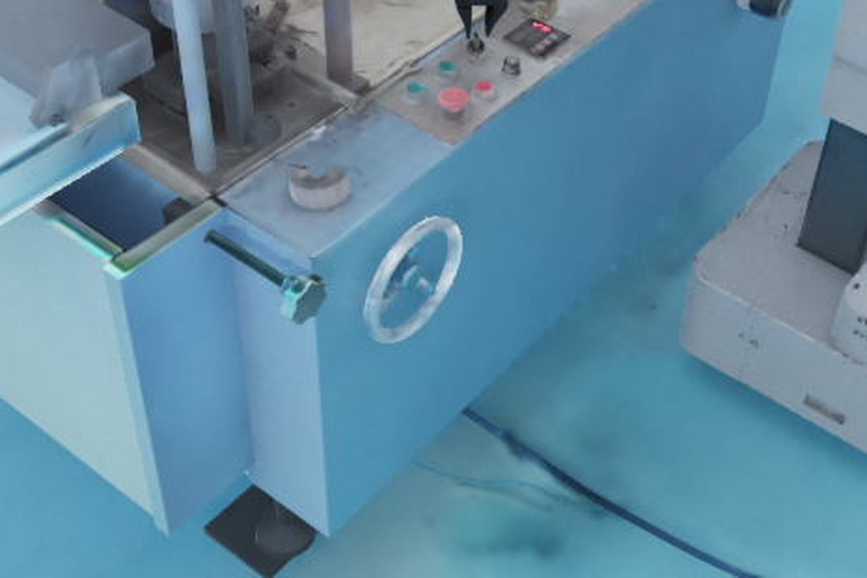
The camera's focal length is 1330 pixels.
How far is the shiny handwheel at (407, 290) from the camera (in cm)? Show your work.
Actual span ≈ 18.1 cm
Opposite edges: (381, 342), (444, 218)
Span in pixels = √((444 − 381)² + (342 − 218)²) = 139 px
Distance from the camera = focal length × actual span / span in pixels = 1330 × 18.1 / 139 = 173.2 cm
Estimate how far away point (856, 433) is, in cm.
228.5
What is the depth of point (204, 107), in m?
1.582
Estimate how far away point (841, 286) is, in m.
2.336
